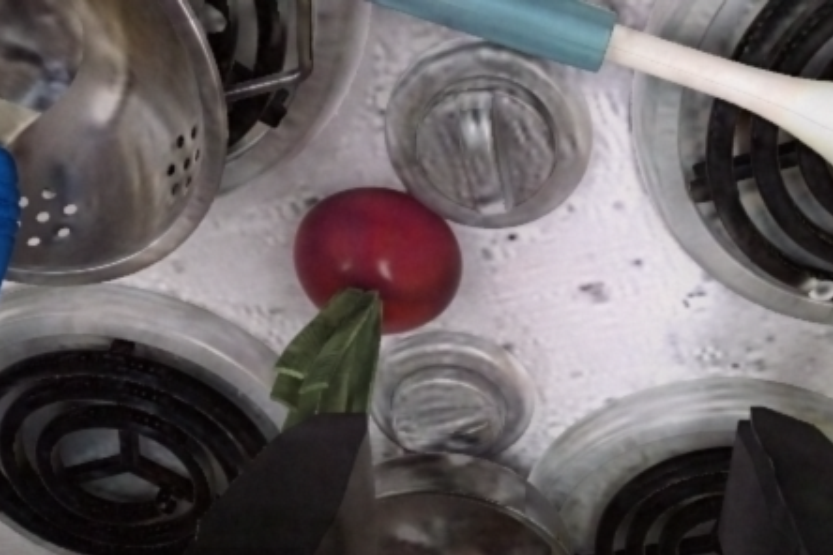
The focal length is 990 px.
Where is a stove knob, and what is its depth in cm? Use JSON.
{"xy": [492, 130], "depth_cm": 24.0}
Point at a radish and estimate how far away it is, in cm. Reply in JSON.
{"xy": [378, 255], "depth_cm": 26.5}
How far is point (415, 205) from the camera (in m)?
0.27
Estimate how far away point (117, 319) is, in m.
0.29
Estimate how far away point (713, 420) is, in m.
0.30
